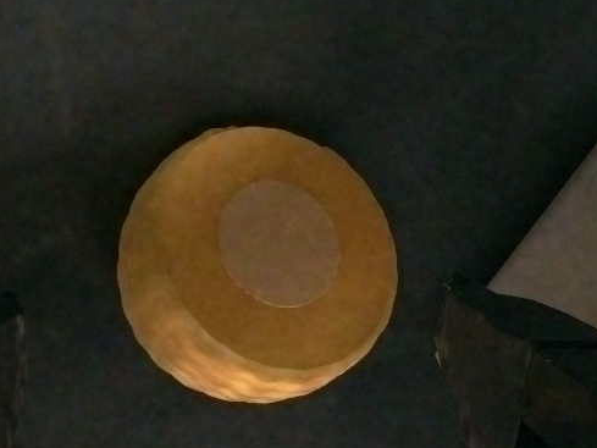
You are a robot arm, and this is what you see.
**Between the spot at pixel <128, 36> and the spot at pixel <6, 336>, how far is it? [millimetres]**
42 mm.

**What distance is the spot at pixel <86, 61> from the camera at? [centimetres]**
13.9 cm.

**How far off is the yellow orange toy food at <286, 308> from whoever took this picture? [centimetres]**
14.1 cm.

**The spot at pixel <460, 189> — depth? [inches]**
7.3 in.

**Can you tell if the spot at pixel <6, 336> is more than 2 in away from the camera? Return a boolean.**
True

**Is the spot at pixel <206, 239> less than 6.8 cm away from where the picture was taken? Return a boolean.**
False

